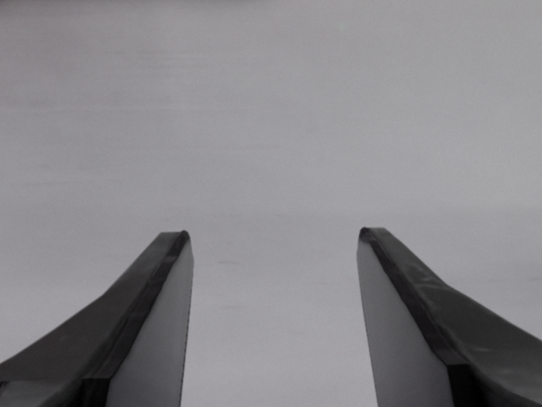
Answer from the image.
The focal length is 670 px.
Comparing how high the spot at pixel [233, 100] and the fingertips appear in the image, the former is higher.
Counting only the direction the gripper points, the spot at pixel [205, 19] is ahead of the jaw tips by 9.5cm.
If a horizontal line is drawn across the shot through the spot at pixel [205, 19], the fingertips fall below it.
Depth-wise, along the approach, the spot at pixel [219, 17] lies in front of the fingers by 9.5cm.
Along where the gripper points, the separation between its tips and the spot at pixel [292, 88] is 9.6cm.
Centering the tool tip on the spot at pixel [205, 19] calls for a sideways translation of 2.0cm to the left.
